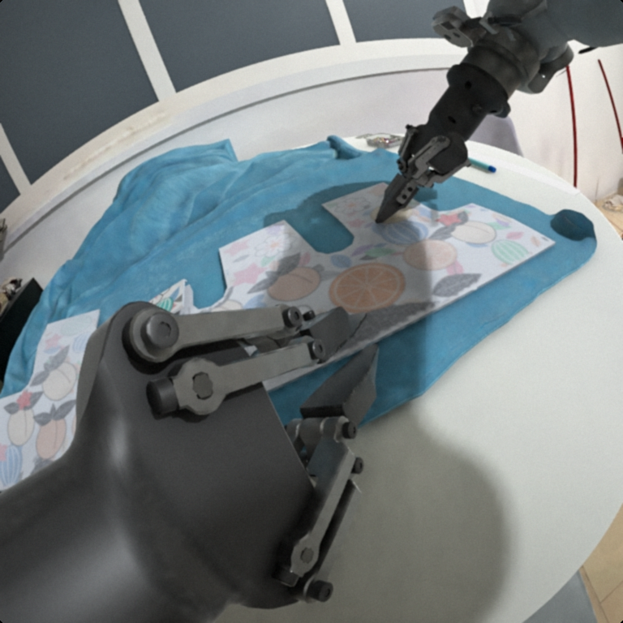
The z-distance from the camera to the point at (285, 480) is 71 millimetres.
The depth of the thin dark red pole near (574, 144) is 937 millimetres.
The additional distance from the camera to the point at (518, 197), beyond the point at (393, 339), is 107 millimetres.
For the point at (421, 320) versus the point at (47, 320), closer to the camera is the point at (421, 320).
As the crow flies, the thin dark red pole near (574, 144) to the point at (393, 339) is 1694 millimetres.
